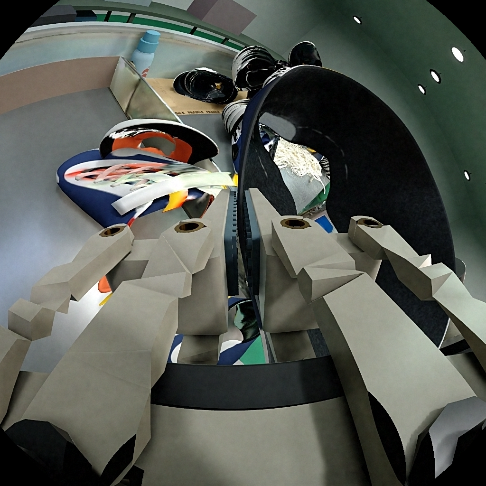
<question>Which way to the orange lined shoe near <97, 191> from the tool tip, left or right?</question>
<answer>left</answer>
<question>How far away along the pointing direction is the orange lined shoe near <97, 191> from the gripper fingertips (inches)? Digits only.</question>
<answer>7.5</answer>
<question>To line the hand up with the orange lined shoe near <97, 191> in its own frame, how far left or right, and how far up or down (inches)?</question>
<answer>left 9.0 and down 0.6</answer>
